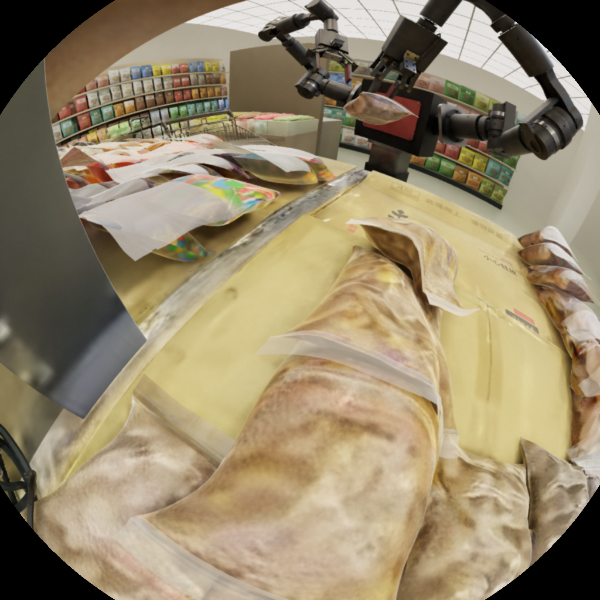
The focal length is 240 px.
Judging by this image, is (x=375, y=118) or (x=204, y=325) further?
(x=375, y=118)

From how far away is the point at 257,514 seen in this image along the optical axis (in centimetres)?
6.8

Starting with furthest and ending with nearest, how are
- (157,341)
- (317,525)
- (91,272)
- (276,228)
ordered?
(276,228) → (157,341) → (91,272) → (317,525)

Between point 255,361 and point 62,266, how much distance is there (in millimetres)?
159

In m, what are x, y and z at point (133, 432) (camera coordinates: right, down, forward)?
(-0.107, 0.085, 0.114)

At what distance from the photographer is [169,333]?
202mm

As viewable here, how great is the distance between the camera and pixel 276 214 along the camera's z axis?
14.10 inches

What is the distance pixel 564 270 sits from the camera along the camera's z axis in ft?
0.818

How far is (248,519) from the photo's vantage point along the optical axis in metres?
0.066

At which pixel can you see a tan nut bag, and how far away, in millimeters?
(403, 246), 204 millimeters

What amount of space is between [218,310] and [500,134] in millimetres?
839

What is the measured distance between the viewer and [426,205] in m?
0.524

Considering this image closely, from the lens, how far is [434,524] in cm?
7.6

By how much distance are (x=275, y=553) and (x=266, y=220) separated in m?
0.362

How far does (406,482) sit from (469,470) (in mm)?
77

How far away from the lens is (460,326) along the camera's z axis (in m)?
0.232

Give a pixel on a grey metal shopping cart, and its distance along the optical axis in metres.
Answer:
(166, 128), 0.997 metres

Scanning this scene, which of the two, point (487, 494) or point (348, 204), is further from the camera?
point (348, 204)

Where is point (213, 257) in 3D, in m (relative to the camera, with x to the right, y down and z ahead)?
(-0.103, -0.050, 0.273)
